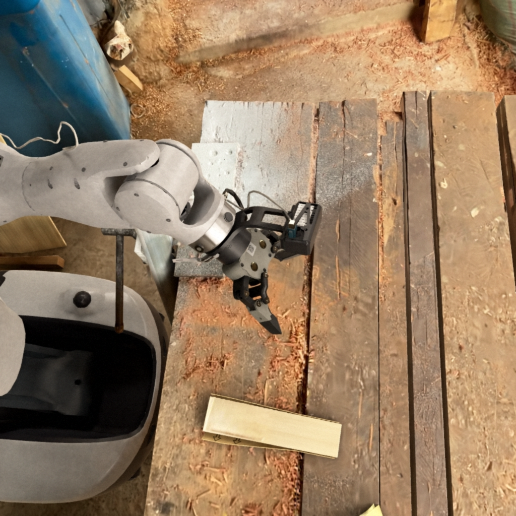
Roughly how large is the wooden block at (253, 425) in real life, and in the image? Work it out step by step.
True size ≈ 21.4 cm
Endpoints: (205, 416), (339, 443)
Apparent size = √((339 - 205)² + (443 - 416)²) = 137 px
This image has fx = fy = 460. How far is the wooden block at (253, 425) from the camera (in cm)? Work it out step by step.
Distance = focal length × true size / apparent size = 460 × 21.4 / 137 = 71.9 cm
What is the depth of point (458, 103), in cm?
92.5
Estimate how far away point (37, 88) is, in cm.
142.9
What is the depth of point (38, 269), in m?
1.73
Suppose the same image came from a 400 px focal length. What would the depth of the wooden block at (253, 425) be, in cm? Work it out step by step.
Distance = focal length × true size / apparent size = 400 × 21.4 / 137 = 62.5 cm
